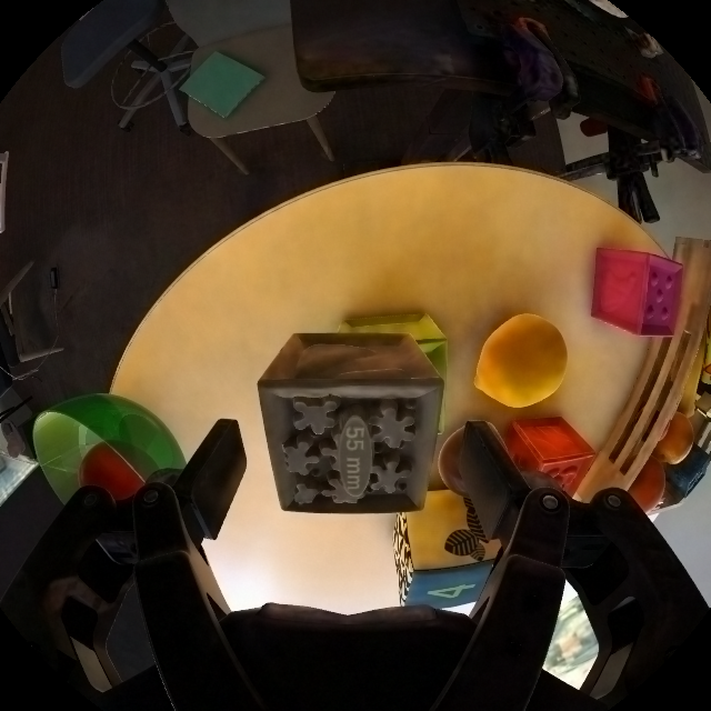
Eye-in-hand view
Is the surface at (314, 350) more distant from the camera than 0.05 meters? Yes or no?
Yes
Can you tell if the hollow block at (343, 457) is more than 0.2 meters away from the camera? Yes or no?
No
The green folder at (220, 92) or the swivel chair at (173, 98), which one's closer? Reply in plain English.
Pretty sure it's the green folder.
Estimate how far the swivel chair at (173, 98) lies from the yellow lemon at (524, 340) in the physical scene. Reply in plain English.
I get 1.543 meters.
From the camera's viewpoint, is the surface at (419, 46) closer in than the surface at (399, 446)? Yes or no?
No
